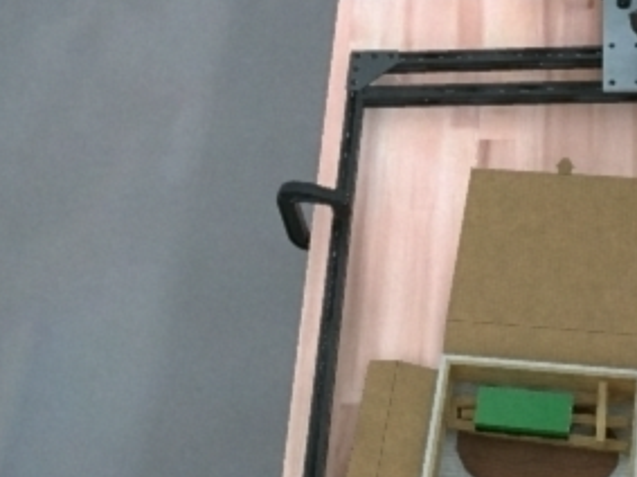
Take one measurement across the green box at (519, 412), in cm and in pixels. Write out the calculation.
Physical size ≈ 9.4 cm
Edges: (477, 408), (571, 417)
Apparent size = √((571 - 477)² + (417 - 408)²) = 94 px
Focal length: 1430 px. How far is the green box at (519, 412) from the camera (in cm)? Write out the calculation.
Distance = focal length × physical size / apparent size = 1430 × 9.4 / 94 = 143.0 cm
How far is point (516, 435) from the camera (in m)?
1.438
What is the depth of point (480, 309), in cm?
151.0
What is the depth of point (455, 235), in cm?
159.3
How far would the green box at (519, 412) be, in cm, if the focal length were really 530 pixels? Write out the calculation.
Distance = focal length × physical size / apparent size = 530 × 9.4 / 94 = 53.0 cm
